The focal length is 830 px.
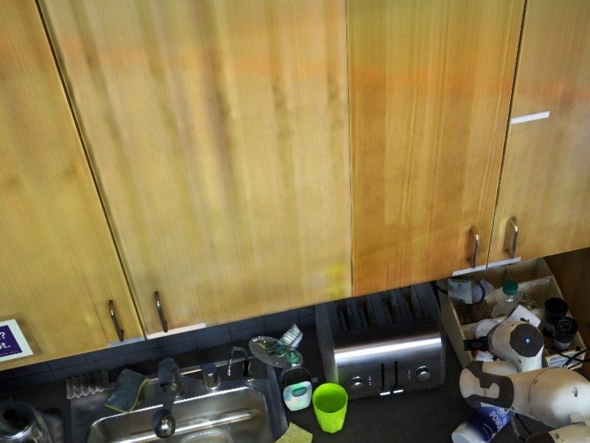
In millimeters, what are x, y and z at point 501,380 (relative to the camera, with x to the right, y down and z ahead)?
(401, 309, 1619)

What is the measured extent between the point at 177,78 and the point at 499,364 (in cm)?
93.8

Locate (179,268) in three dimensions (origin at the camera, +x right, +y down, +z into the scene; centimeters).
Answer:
(-22.9, 9.3, 164.0)

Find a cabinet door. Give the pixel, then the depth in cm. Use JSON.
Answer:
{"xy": [405, 101], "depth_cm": 146.4}

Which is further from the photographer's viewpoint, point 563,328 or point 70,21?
point 563,328

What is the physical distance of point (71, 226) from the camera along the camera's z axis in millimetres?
1503

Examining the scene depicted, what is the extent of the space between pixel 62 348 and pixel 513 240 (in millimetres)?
973

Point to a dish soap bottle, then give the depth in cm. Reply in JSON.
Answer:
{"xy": [302, 383], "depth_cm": 207.0}

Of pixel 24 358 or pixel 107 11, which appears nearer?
pixel 107 11

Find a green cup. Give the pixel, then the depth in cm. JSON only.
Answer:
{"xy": [326, 414], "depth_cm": 202.8}

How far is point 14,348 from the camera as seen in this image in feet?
5.569

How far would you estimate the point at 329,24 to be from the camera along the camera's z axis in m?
1.325

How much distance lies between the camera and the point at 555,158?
5.412 feet

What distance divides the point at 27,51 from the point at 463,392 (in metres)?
1.124

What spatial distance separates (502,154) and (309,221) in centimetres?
39.7

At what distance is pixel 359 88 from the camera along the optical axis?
1.424 m

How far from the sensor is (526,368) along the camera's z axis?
1.741 m

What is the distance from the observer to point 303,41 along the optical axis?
1336 mm

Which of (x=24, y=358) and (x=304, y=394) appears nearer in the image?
(x=24, y=358)

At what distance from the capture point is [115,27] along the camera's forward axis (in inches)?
49.10
